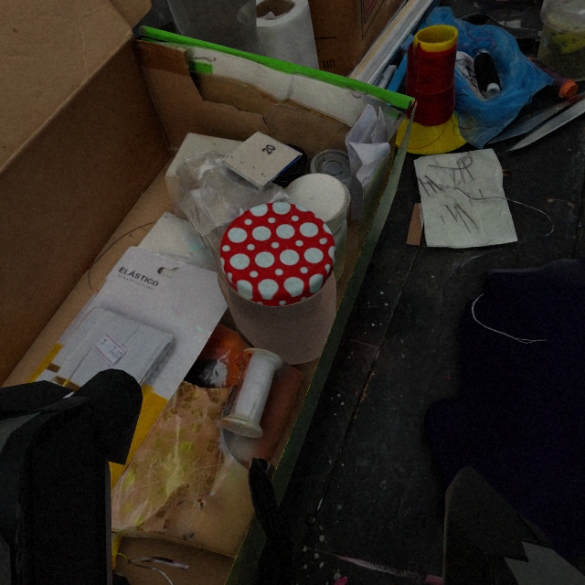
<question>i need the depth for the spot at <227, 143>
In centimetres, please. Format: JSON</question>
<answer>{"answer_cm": 33.4}</answer>
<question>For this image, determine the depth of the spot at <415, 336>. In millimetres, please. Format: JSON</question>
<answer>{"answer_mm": 317}</answer>
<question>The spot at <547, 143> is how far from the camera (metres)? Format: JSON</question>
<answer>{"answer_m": 0.403}</answer>
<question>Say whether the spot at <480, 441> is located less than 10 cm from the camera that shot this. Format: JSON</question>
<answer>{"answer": false}</answer>
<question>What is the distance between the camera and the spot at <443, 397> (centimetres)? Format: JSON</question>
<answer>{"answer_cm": 28.9}</answer>
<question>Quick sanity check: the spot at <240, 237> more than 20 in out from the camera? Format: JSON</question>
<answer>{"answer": false}</answer>
